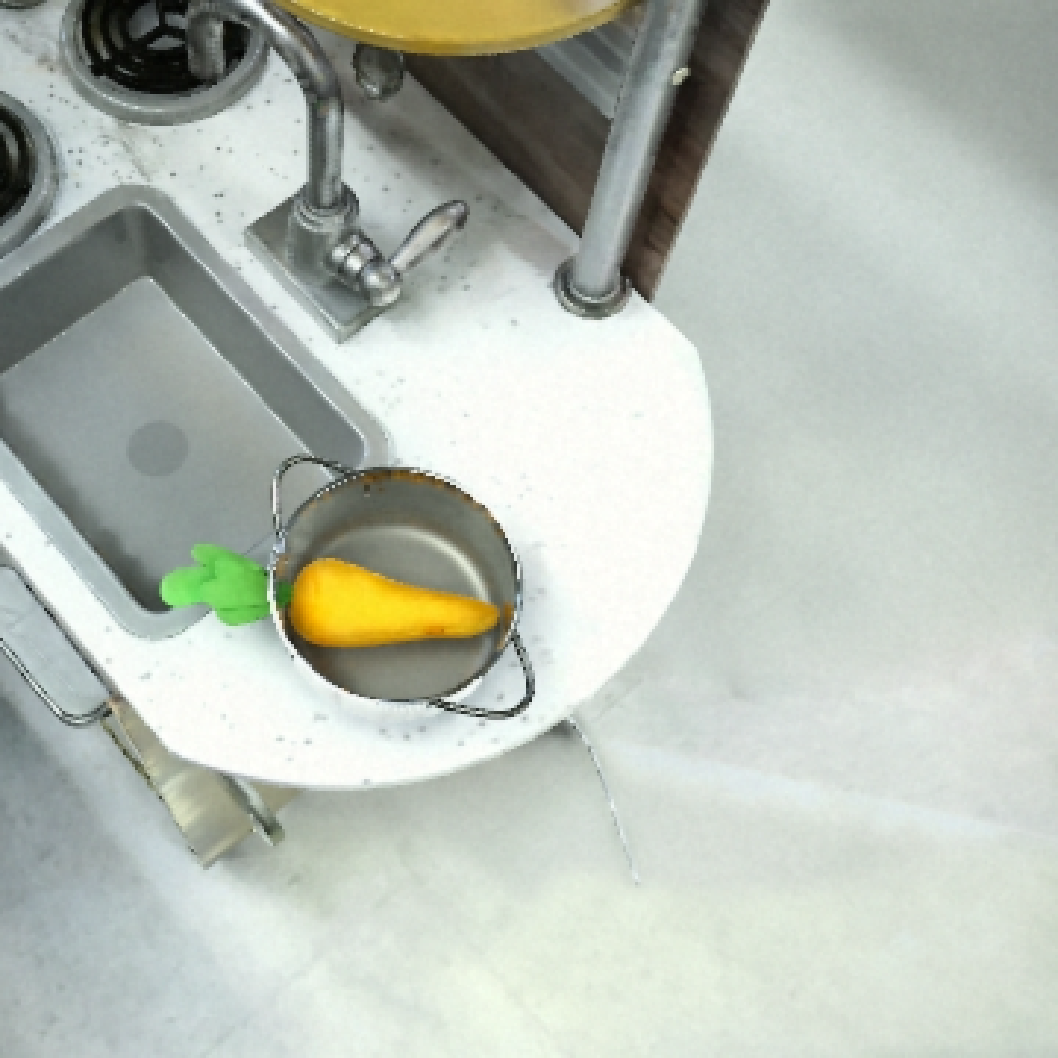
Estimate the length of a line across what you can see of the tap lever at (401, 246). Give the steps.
Physical size ≈ 7.1 cm
Endpoints: (358, 290), (446, 202)
Size in pixels = √((446 − 358)² + (290 − 202)²) = 124 px
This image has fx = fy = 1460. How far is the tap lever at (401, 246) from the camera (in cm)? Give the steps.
Depth = focal length × physical size ÷ size in pixels = 1460 × 7.1 ÷ 124 = 83.6 cm
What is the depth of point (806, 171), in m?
1.584
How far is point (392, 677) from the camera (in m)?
0.784
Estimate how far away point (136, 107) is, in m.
0.909
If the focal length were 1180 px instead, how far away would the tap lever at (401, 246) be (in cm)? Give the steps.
Depth = focal length × physical size ÷ size in pixels = 1180 × 7.1 ÷ 124 = 67.6 cm
